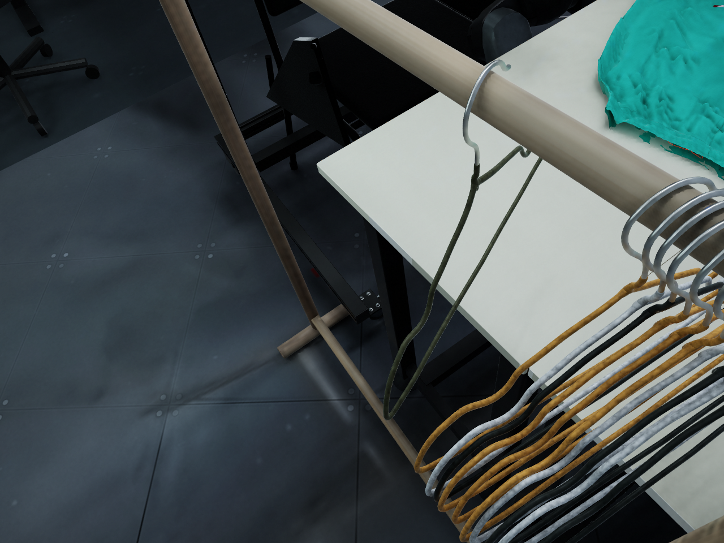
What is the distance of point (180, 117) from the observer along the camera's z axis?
2125mm

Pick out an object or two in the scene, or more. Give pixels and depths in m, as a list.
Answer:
- black hanger (718, 373): 0.276 m
- wooden clothes rack (581, 156): 0.259 m
- light grey hanger (555, 503): 0.297 m
- orange hanger (713, 335): 0.293 m

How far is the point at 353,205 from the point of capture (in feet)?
2.331

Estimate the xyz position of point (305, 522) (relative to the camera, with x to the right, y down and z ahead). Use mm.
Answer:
(-126, 562, 1223)

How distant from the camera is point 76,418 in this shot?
4.750 feet

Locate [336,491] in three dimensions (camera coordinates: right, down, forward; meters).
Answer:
(-0.058, 0.504, 1.252)

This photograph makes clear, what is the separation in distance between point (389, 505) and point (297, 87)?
3.388ft

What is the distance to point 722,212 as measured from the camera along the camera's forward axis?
225 mm

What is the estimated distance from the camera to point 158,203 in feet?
6.133

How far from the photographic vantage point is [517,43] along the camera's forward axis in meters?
1.032

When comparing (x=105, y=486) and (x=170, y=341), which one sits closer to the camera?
(x=105, y=486)

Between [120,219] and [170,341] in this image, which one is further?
[120,219]

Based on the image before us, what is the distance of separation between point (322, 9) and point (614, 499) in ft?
3.473

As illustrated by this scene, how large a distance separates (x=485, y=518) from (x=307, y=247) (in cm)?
122.4

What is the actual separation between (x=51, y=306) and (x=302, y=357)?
833 millimetres

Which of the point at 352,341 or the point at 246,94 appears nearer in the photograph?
the point at 352,341

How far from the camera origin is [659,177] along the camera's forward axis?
24.0cm

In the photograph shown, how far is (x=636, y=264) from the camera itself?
1.937ft
